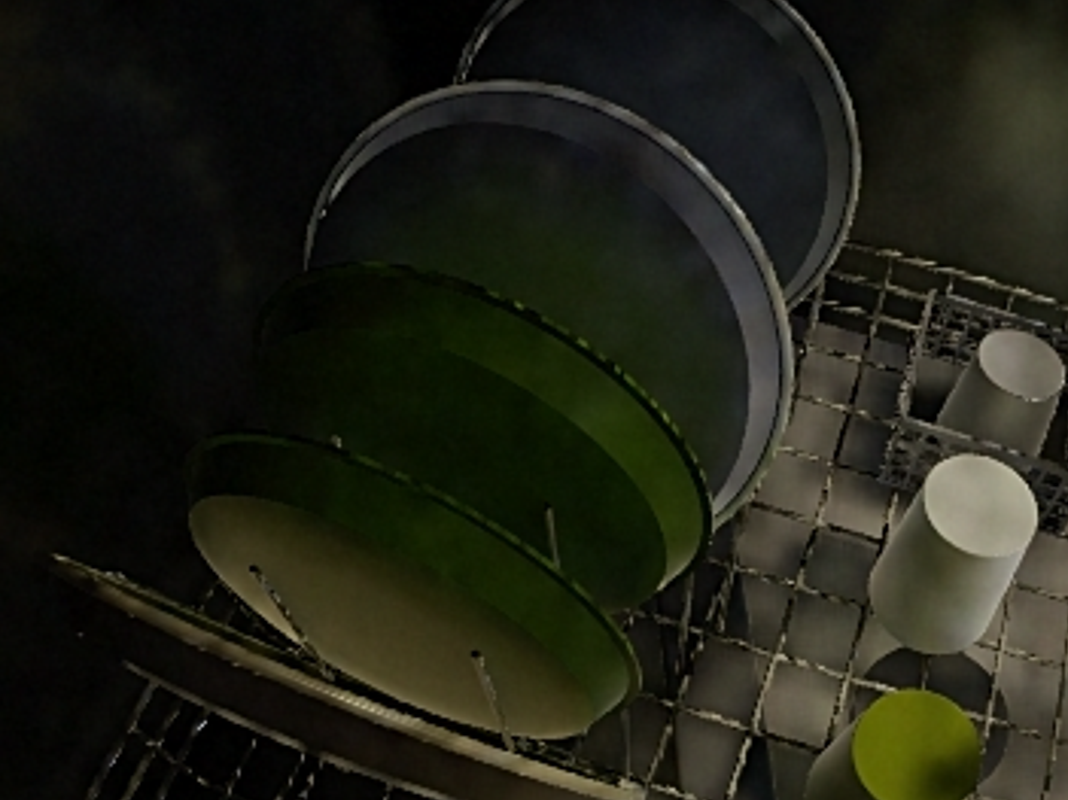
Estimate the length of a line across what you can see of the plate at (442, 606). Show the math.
Physical size ≈ 17.8 cm
Opposite edges: (182, 476), (632, 701)
Size in pixels = √((632 - 182)² + (701 - 476)²) = 503 px
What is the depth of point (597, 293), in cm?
35.1
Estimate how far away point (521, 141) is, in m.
0.327
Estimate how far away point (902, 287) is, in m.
0.613
